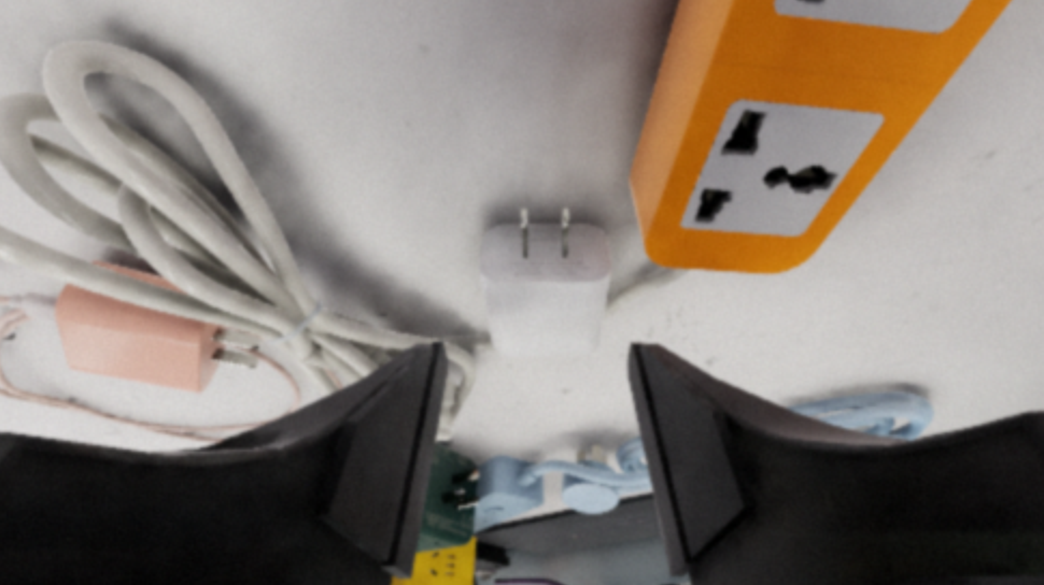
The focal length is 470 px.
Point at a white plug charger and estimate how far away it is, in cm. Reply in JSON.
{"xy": [534, 312], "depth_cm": 15.7}
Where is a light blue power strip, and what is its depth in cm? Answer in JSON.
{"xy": [513, 491], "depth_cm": 31.6}
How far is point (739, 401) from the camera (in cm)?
9.5
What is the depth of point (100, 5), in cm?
10.8
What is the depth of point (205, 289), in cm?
12.2
